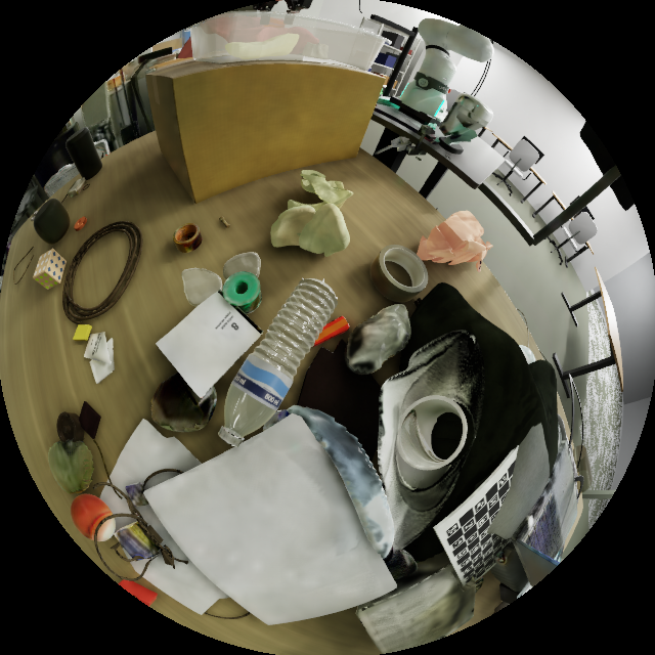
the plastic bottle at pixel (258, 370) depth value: 0.23 meters
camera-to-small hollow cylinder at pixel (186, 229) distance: 0.31 meters
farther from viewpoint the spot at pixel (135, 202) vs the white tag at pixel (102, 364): the spot at pixel (135, 202)
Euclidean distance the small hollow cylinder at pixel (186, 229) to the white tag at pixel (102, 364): 0.26 meters
